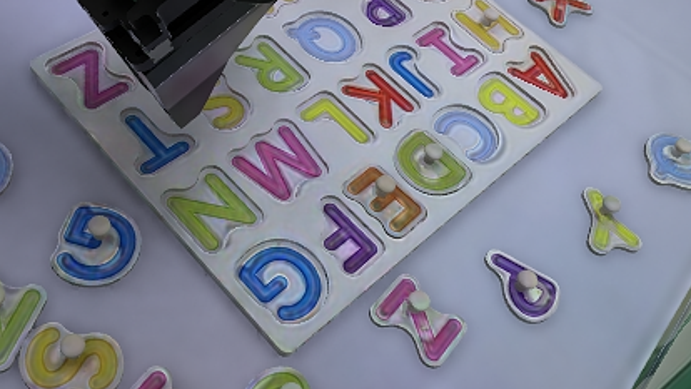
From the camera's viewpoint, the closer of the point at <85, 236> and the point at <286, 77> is the point at <85, 236>.
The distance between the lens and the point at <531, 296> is 397 mm.
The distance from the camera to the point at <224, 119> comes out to 409 mm.
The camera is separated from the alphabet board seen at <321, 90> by 436 mm.
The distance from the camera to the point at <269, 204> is 382 mm.
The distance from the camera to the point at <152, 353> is 329 mm.
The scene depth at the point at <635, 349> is 400 mm.
